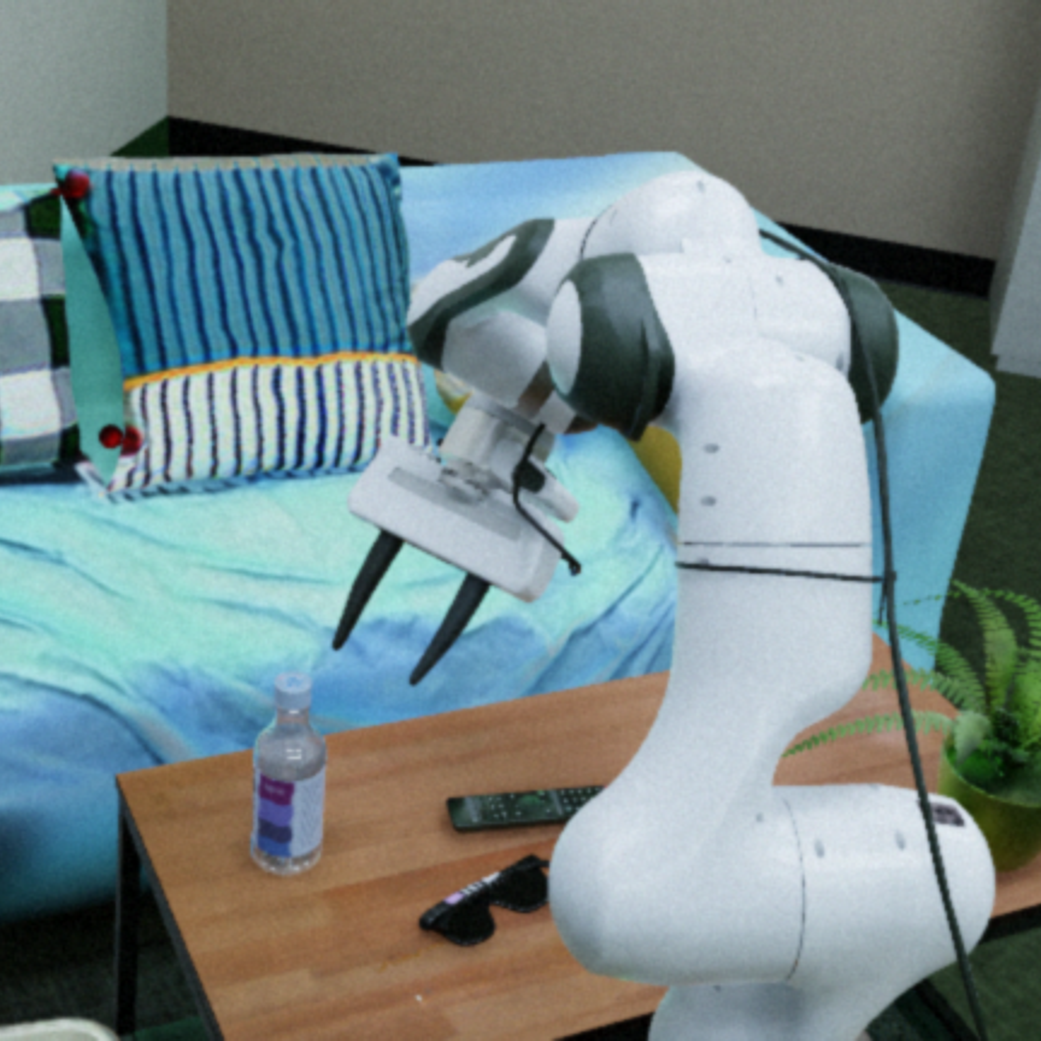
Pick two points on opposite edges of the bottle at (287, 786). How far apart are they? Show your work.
True size ~ 6.4 cm
Opposite edges: (253, 786), (324, 788)
Size in the image = sqrt((324 - 253)**2 + (788 - 786)**2) = 71 px
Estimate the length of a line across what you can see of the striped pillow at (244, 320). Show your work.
True size ~ 42.6 cm
Opposite edges: (225, 156), (262, 472)
Size in the image = sqrt((262 - 225)**2 + (472 - 156)**2) = 318 px
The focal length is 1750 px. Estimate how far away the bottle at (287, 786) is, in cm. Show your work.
Distance from the camera = focal length * true size / size in the image = 1750 * 6.4 / 71 = 157.7 cm
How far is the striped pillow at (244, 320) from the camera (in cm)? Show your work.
Distance from the camera = focal length * true size / size in the image = 1750 * 42.6 / 318 = 234.4 cm
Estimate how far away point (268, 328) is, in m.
2.24
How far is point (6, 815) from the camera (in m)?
1.93
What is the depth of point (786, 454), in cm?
94.9
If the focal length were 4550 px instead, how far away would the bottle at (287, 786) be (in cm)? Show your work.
Distance from the camera = focal length * true size / size in the image = 4550 * 6.4 / 71 = 410.1 cm
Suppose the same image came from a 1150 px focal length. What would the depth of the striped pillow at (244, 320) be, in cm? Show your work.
Distance from the camera = focal length * true size / size in the image = 1150 * 42.6 / 318 = 154.1 cm
